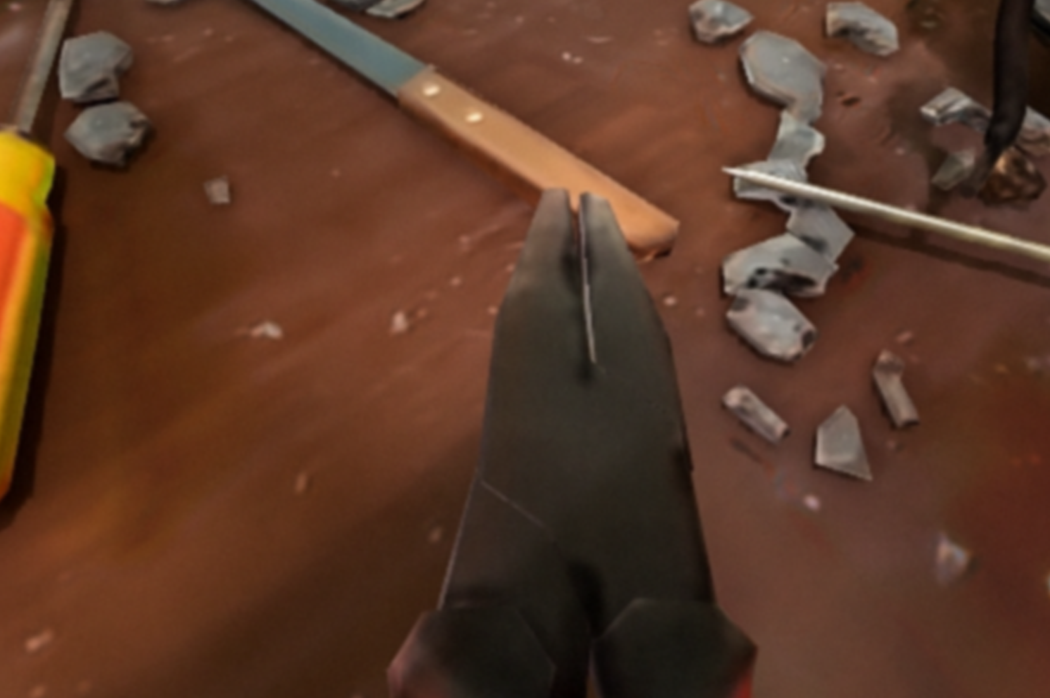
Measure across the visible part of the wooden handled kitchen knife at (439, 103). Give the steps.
Actual size ≈ 2.1 cm
Edge pixels: (424, 128), (455, 79)
Apparent size = √((455 − 424)² + (128 − 79)²) = 58 px
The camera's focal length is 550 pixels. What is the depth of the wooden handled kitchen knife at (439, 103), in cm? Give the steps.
Depth = focal length × actual size ÷ apparent size = 550 × 2.1 ÷ 58 = 19.9 cm
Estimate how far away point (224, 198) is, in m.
0.185
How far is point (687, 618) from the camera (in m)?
0.066
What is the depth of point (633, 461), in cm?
7.7
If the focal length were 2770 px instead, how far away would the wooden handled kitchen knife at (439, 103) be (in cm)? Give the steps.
Depth = focal length × actual size ÷ apparent size = 2770 × 2.1 ÷ 58 = 100.3 cm
